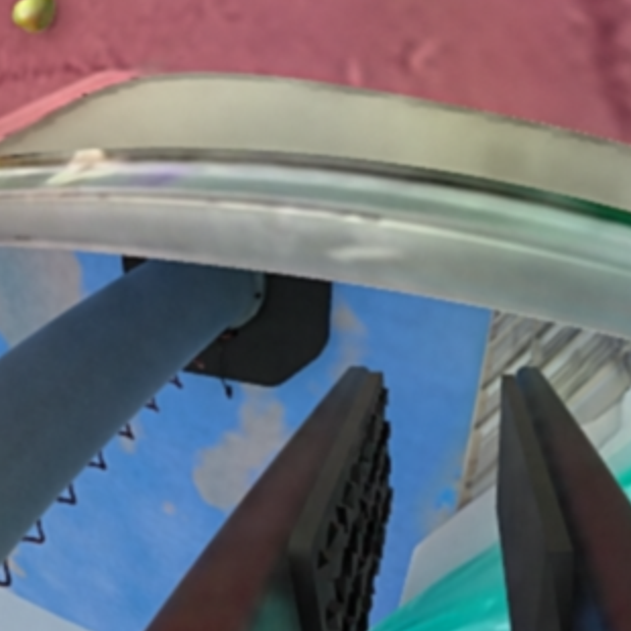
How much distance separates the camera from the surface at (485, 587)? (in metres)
0.243
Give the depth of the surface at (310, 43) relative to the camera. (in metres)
0.118
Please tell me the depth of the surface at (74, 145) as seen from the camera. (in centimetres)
15.5
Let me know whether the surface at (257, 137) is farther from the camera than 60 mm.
yep
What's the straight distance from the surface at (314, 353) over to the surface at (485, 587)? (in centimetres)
79.6
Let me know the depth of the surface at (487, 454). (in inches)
18.8
